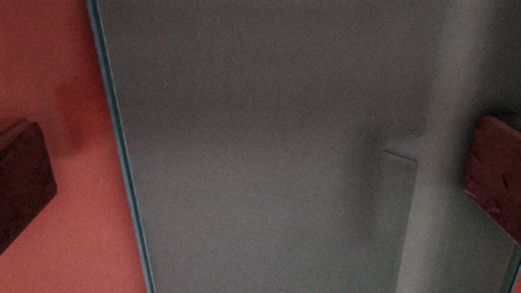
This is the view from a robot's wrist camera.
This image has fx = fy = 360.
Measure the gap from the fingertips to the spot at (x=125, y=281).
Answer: It measures 6.1 cm.
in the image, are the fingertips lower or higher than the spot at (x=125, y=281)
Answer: In the image, the fingertips appear higher than the spot at (x=125, y=281).
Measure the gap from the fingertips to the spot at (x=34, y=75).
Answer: It measures 5.2 cm.
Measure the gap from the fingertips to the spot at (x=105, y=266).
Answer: It measures 6.0 cm.
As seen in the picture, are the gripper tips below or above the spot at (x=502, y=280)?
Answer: In the picture, the gripper tips are above the spot at (x=502, y=280).
